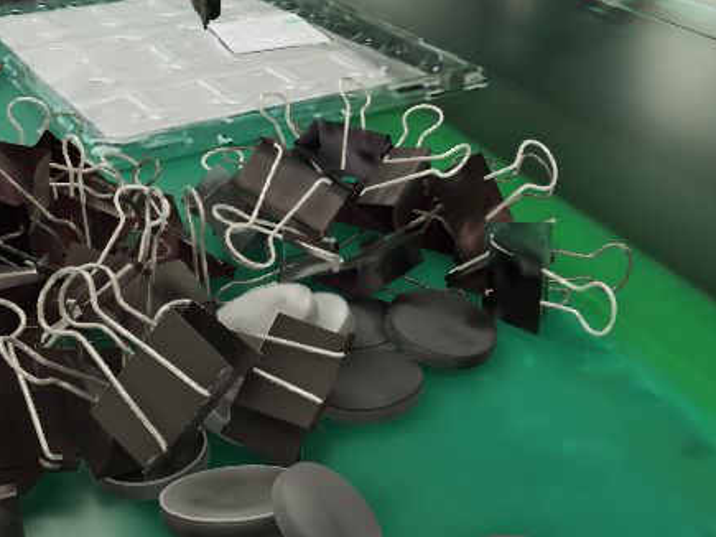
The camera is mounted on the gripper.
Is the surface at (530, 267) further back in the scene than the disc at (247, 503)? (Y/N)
Y
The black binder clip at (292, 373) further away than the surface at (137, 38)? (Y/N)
N
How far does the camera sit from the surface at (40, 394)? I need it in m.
0.292 metres
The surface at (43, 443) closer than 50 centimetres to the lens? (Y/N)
Y
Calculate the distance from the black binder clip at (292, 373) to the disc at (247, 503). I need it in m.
0.049 metres
